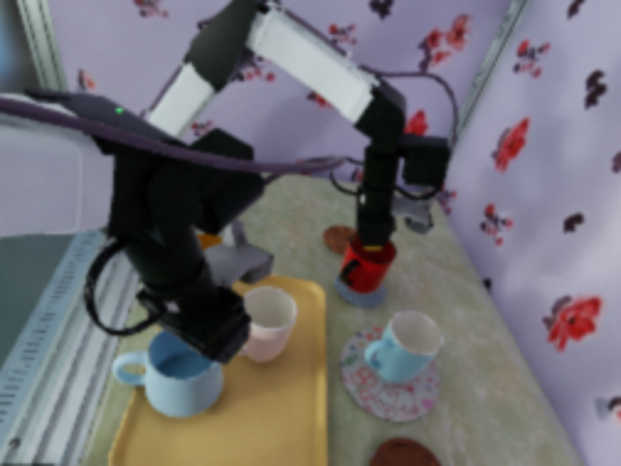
Q1. For the light blue cup at (415, 346), is its width over 0.049m?
A. Yes
B. No
A1. A

Q2. which is nearer, the light blue cup at (415, 346) or the blue cup at (176, 395)
A. the blue cup
B. the light blue cup
A2. A

Q3. What's the biggest dimension of the light blue cup at (415, 346)?
A. 0.48m
B. 0.11m
C. 0.23m
D. 0.98m
A3. B

